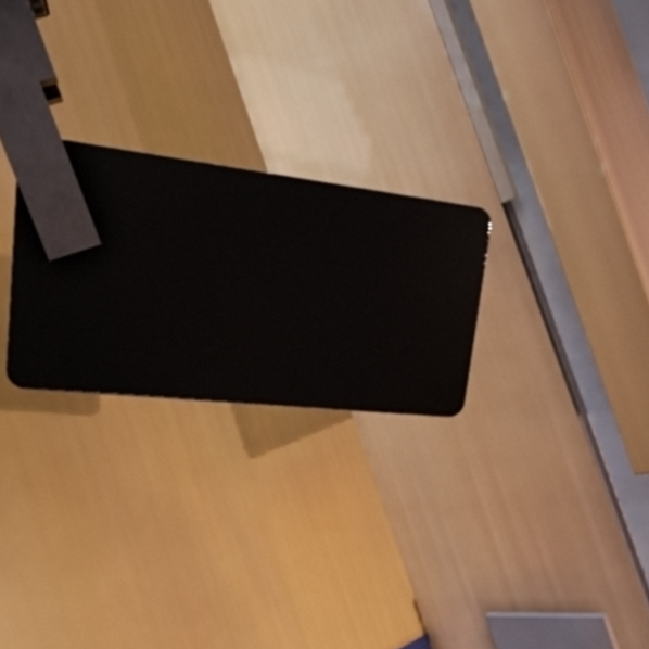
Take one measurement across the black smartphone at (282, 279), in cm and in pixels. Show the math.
Physical size: about 16.0 cm
Endpoints: (10, 262), (480, 293)
Apparent size = sqrt((480 - 10)^2 + (293 - 262)^2) = 471 px
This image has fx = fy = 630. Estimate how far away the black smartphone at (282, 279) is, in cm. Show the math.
Depth = focal length * physical size / apparent size = 630 * 16.0 / 471 = 21.4 cm
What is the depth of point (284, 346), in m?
0.217
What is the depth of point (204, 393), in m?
0.213
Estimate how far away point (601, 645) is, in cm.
42.2
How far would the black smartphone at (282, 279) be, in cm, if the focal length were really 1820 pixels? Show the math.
Depth = focal length * physical size / apparent size = 1820 * 16.0 / 471 = 61.8 cm
